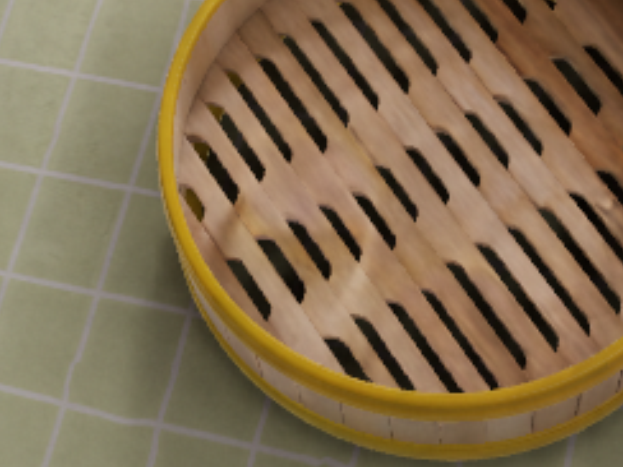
Query: Checking: how far is pixel (248, 238) from my camera right now?
[A] 40.5 centimetres [B] 70.9 centimetres
Result: [B]
Query: Checking: how far is pixel (236, 325) from my camera right now?
[A] 19.5 centimetres [B] 120.0 centimetres [C] 65.5 centimetres [D] 35.8 centimetres
Result: [C]
Query: Checking: how far is pixel (537, 116) from my camera right now?
[A] 71.9 centimetres [B] 37.2 centimetres
Result: [A]
